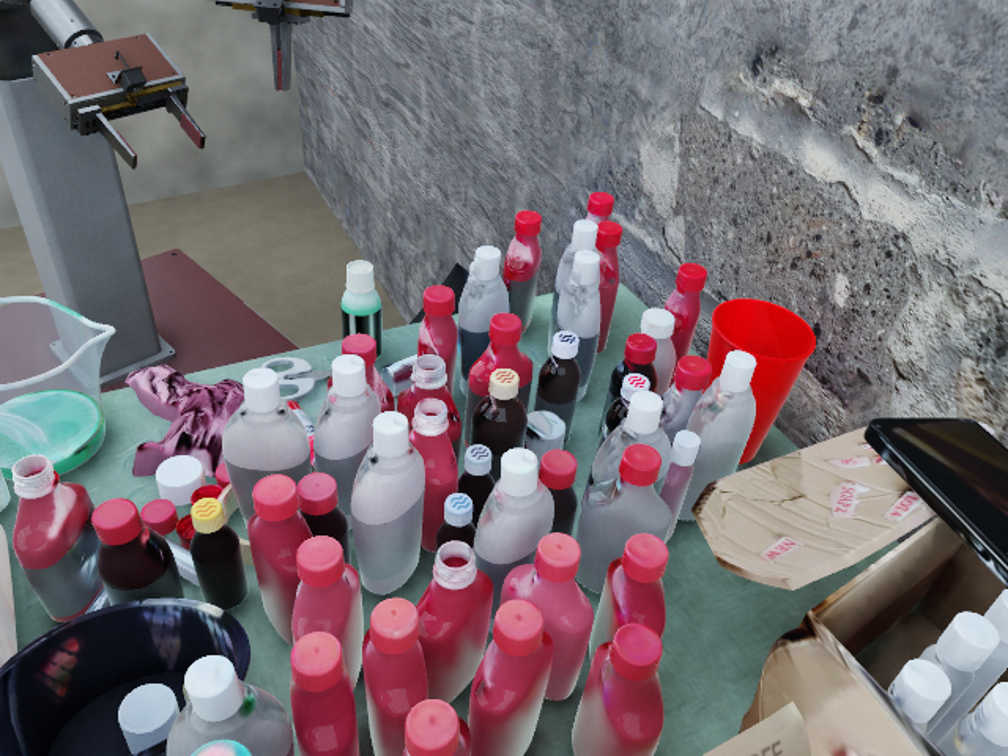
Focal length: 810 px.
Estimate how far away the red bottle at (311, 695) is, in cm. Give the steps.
Actual span ≈ 3.8 cm
Edge pixels: (289, 698), (352, 692)
Span in pixels = √((352 − 289)² + (698 − 692)²) = 63 px
Distance = focal length × actual span / span in pixels = 810 × 3.8 / 63 = 48.9 cm
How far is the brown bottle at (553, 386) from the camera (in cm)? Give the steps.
Actual span ≈ 4.1 cm
Edge pixels: (537, 384), (577, 391)
Span in pixels = √((577 − 537)² + (391 − 384)²) = 41 px
Distance = focal length × actual span / span in pixels = 810 × 4.1 / 41 = 81.0 cm
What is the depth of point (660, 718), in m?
0.519
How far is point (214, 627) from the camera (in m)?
0.602
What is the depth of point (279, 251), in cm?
250.8
